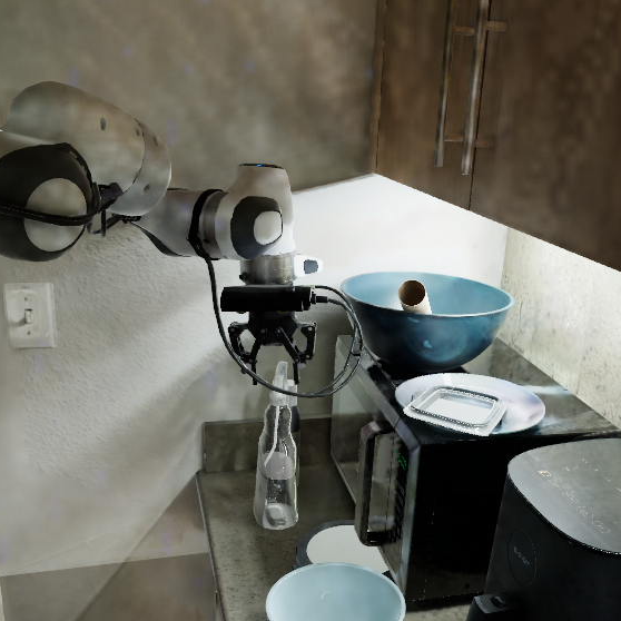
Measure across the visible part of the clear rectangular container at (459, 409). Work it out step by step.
True size ≈ 13.8 cm
Endpoints: (411, 397), (503, 420)
Size in pixels = √((503 - 411)² + (420 - 397)²) = 95 px
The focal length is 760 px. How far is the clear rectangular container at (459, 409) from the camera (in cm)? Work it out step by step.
Depth = focal length · true size / size in pixels = 760 · 13.8 / 95 = 110.4 cm
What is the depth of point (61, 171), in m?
0.68
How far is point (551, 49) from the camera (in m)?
0.77
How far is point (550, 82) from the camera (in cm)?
77.9
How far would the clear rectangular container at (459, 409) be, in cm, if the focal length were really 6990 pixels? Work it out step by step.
Depth = focal length · true size / size in pixels = 6990 · 13.8 / 95 = 1015.4 cm
